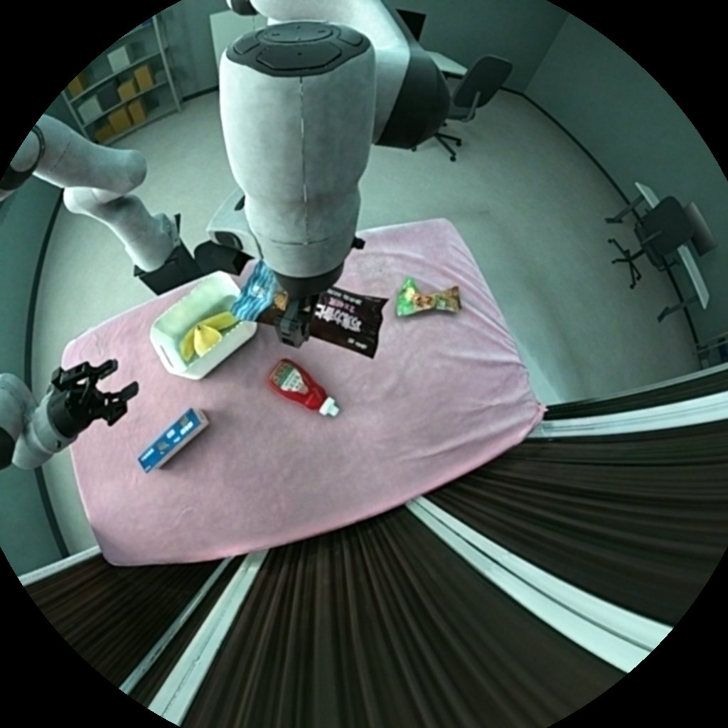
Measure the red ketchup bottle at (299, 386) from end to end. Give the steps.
Physical size ≈ 14.0 cm
Endpoints: (273, 368), (324, 403)
Size in pixels = √((324 - 273)² + (403 - 368)²) = 62 px
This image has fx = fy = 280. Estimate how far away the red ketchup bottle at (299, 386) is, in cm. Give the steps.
Distance = focal length × physical size / size in pixels = 280 × 14.0 / 62 = 63.2 cm
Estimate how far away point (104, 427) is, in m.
0.539
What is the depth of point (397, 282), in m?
0.748
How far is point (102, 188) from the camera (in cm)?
32.5
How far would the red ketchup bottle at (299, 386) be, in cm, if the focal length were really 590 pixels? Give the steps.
Distance = focal length × physical size / size in pixels = 590 × 14.0 / 62 = 133.2 cm
